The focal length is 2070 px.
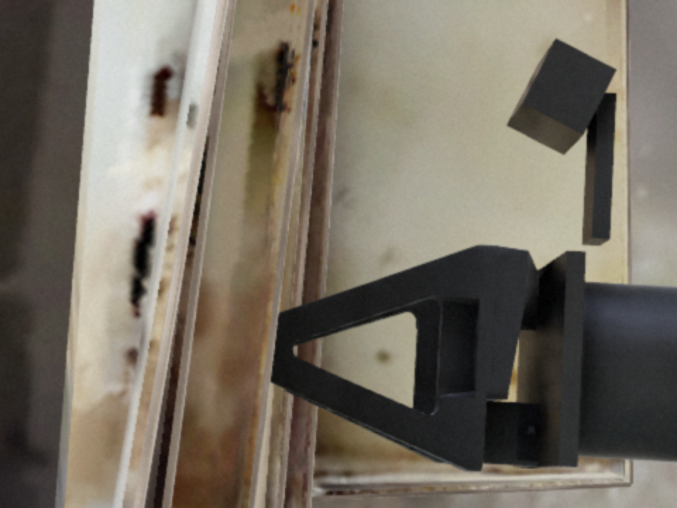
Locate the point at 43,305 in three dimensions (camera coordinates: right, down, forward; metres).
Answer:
(-0.046, 0.008, 0.321)

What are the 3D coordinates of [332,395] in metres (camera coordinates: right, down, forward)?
(-0.002, 0.043, 0.627)

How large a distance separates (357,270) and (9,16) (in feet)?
2.137

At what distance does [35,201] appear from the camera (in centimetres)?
32.2

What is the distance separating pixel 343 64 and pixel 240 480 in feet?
1.455

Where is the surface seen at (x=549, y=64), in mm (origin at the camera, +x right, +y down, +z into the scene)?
(68, -61, 664)

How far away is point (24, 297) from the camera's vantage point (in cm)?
32.1

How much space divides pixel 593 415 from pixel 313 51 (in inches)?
7.29

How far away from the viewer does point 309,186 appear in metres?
0.748

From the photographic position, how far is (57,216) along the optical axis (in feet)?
1.058

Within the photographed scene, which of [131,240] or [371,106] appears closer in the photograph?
[131,240]

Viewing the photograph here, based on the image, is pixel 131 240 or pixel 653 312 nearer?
pixel 131 240

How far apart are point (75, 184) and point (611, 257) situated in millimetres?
674

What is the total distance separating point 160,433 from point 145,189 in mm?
85

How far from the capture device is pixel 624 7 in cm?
96.9

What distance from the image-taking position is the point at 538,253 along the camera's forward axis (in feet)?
3.207

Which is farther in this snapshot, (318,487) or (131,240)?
(318,487)

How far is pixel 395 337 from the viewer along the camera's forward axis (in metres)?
0.970

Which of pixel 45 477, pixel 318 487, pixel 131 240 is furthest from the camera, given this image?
pixel 318 487

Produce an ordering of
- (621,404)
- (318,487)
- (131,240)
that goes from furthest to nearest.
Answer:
(318,487)
(621,404)
(131,240)

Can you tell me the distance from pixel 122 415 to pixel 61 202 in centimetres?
9.7

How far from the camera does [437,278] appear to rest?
62.2 cm

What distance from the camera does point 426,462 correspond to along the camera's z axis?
0.965m
